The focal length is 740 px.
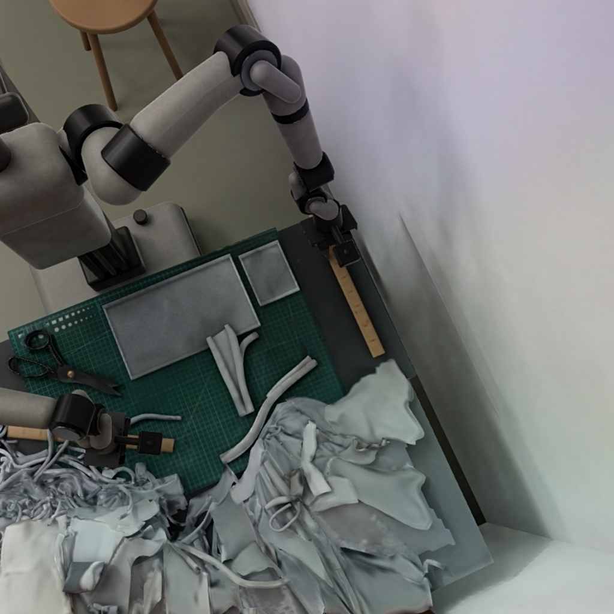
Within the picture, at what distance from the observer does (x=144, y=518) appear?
1.376m

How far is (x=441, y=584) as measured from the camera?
1444mm

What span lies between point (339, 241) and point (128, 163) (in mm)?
488

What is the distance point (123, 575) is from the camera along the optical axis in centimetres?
131.4

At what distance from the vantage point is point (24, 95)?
2445 mm

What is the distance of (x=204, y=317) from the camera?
1.541m

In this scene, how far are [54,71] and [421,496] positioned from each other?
1.873 metres

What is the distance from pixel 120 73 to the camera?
8.111ft

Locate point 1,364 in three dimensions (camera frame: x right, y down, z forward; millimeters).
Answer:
(-627, 119, 1512)

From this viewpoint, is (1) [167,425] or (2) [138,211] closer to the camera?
(1) [167,425]

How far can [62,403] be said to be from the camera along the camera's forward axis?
119.6cm

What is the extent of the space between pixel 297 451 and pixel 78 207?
0.608m

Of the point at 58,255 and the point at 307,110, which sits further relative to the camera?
the point at 58,255

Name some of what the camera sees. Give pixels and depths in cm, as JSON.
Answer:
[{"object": "black scissors", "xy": [105, 386], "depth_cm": 149.5}, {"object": "light brown wooden ruler", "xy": [359, 310], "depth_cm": 153.0}, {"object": "long white strip", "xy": [275, 390], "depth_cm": 148.9}]

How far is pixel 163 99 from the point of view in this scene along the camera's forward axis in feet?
3.515

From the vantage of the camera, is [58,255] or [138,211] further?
[138,211]

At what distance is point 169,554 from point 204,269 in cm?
57.4

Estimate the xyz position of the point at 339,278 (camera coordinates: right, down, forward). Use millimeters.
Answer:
(69, -60, 1546)
